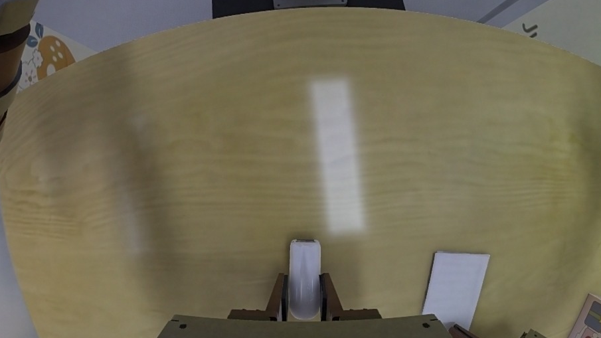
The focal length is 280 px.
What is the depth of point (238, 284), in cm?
25.6
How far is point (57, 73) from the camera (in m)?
0.216
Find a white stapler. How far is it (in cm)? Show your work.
Location: (301, 302)
Endpoints: (304, 319), (305, 239)
Size in the image = sqrt((305 - 304)^2 + (319 - 239)^2) = 80 px
Physical size: about 6.1 cm
Distance from the camera = focal length * physical size / size in the image = 280 * 6.1 / 80 = 21.4 cm
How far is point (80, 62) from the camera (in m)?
0.216
